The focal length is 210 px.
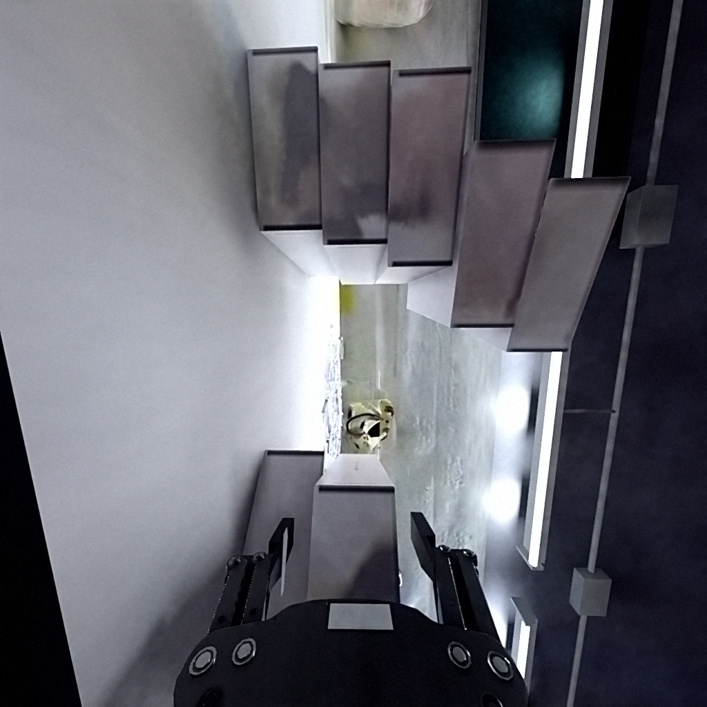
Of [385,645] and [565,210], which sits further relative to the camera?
[565,210]

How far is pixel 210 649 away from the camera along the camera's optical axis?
58mm

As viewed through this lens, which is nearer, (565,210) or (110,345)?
(110,345)

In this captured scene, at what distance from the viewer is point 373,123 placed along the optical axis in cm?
14.7

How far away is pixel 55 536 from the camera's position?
54 mm

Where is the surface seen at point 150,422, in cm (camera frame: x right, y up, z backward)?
(-7.6, -2.6, -7.8)

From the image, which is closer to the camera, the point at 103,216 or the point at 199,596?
the point at 103,216

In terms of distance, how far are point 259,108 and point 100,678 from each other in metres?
0.29

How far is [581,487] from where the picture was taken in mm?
855

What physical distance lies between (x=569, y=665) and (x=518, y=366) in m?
1.45

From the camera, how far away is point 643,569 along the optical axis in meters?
0.89

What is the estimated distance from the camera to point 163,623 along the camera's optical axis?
0.08 metres

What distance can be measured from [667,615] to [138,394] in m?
2.03

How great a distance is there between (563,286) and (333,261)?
0.18m

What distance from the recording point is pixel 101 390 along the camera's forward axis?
63 mm

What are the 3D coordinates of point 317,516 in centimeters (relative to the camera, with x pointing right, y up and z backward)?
(-2.2, -9.7, -12.4)

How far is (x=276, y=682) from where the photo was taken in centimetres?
5.3
